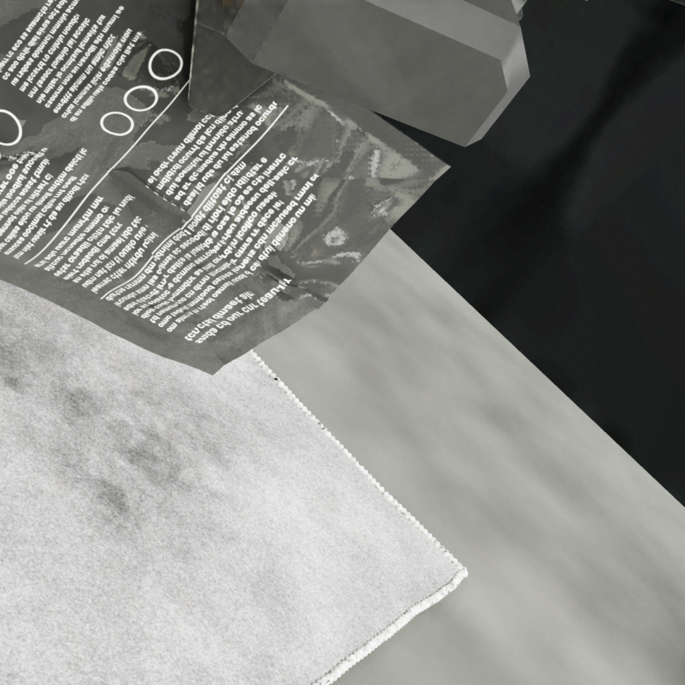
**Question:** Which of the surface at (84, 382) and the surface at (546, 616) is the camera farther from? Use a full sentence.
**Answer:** Seen from the camera, of the surface at (84, 382) and the surface at (546, 616) the further one is the surface at (546, 616).

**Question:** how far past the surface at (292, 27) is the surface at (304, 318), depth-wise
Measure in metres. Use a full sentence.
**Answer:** The surface at (304, 318) is more remote from the camera than the surface at (292, 27) by 0.509 meters.

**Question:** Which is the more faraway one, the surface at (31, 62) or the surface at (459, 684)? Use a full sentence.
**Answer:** Between the surface at (31, 62) and the surface at (459, 684), the object deeper in the scene is the surface at (459, 684).

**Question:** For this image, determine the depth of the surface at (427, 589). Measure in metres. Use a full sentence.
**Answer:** The range from the camera to the surface at (427, 589) is 0.555 meters.

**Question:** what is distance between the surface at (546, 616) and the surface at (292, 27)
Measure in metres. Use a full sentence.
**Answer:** Going straight from the surface at (546, 616) to the surface at (292, 27) covers 0.466 meters.

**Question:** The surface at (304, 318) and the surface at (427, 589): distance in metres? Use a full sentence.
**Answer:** In the real scene, the surface at (304, 318) and the surface at (427, 589) are separated by 0.230 meters, point to point.

